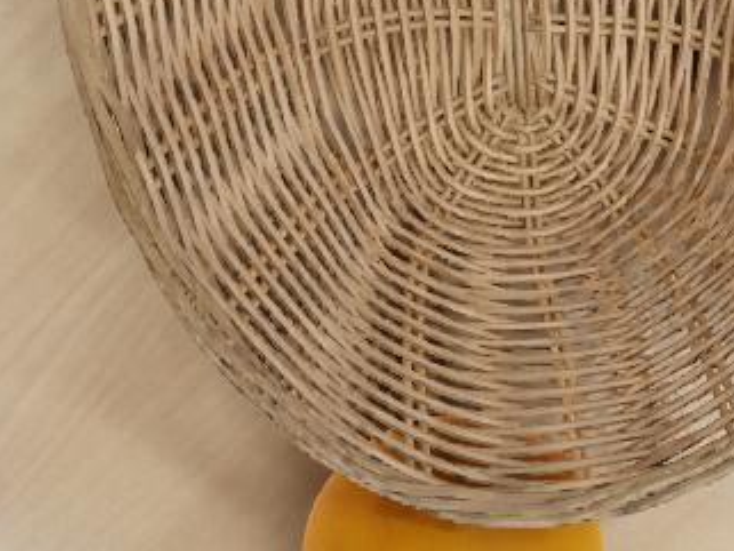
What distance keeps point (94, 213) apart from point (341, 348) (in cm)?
6.5

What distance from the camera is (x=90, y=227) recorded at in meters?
0.255

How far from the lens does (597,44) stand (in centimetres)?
24.9

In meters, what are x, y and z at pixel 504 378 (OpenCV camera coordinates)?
(0.025, 0.019, 0.233)

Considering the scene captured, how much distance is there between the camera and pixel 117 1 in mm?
207

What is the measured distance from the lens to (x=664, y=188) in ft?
0.861

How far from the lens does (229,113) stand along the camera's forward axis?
0.741ft

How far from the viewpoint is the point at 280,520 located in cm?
27.0

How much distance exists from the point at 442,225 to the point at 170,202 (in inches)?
2.64

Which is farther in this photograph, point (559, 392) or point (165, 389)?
point (165, 389)

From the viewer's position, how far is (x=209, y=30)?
0.227 meters

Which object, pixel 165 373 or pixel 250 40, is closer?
pixel 250 40

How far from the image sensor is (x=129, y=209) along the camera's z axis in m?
0.203

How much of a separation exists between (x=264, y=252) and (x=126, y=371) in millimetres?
56

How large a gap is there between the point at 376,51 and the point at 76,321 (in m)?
0.082

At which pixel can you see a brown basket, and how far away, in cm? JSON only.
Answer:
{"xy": [522, 5], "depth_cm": 24.9}

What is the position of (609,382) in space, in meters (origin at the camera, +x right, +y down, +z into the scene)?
(0.044, 0.020, 0.231)
